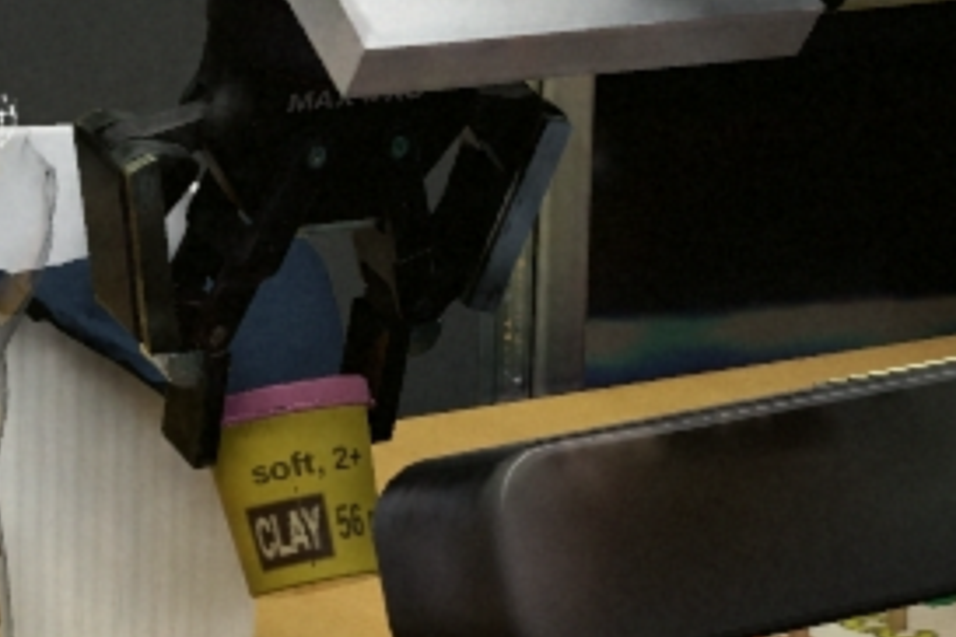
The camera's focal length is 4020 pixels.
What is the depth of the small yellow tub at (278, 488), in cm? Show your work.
Real size ≈ 5.1 cm
Opposite edges: (284, 413), (310, 594)
Size in the image = √((310 − 284)² + (594 − 413)²) = 183 px
Distance from the camera = focal length × real size ÷ size in the image = 4020 × 5.1 ÷ 183 = 112.0 cm
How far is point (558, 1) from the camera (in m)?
0.975
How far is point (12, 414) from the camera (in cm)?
131.5
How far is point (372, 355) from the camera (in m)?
1.126
